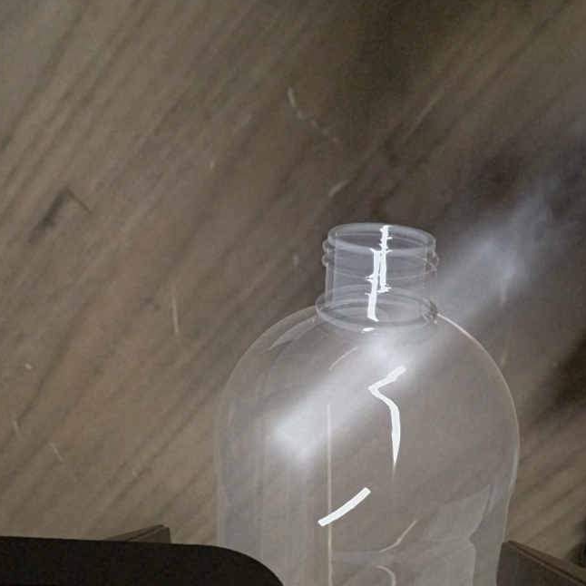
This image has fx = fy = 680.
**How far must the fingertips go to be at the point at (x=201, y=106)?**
118mm

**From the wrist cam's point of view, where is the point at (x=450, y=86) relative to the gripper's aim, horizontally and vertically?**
Right 28mm and up 89mm

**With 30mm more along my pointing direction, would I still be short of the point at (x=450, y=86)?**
Yes

